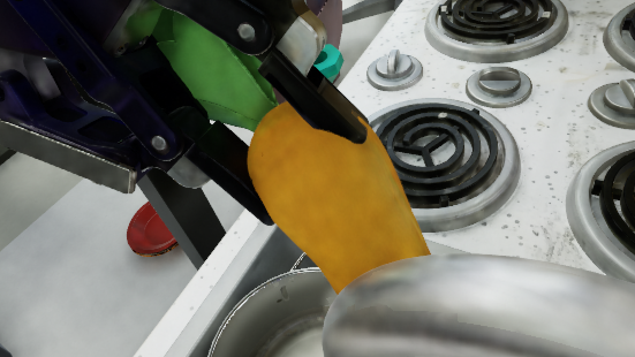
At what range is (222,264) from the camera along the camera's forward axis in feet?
1.083

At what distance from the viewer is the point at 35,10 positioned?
12.8 centimetres

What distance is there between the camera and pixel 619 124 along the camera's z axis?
34.4 centimetres

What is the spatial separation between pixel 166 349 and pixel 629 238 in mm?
285

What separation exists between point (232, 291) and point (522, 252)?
189 mm

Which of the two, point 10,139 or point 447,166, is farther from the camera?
point 447,166

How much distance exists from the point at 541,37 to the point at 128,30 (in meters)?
0.394

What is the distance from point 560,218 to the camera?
0.995 feet

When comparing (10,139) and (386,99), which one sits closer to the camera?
(10,139)

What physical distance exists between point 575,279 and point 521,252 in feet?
0.786

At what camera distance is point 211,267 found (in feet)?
1.083

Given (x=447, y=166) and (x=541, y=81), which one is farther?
(x=541, y=81)

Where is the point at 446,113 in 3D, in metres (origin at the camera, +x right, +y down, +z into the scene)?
(0.102, -0.051, 0.366)

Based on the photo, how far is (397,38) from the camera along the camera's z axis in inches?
19.15

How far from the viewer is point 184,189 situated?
2.543 feet

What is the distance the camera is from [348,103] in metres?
0.147

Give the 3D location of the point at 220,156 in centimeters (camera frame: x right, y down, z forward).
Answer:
(-3.1, -0.7, 14.9)
